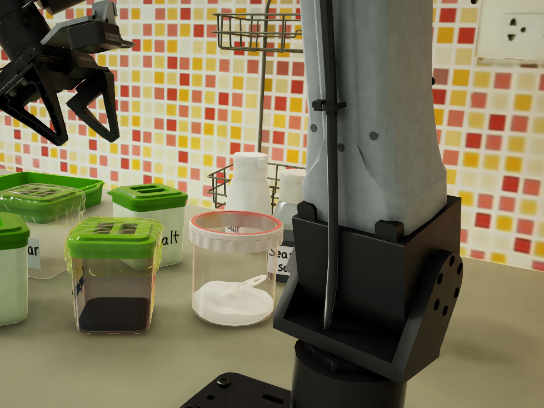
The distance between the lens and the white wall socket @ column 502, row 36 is 26 in.
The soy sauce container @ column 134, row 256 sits 18 in from the camera.
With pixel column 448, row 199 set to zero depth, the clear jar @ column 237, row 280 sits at 8 in.
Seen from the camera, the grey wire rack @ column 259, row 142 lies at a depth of 33 in.
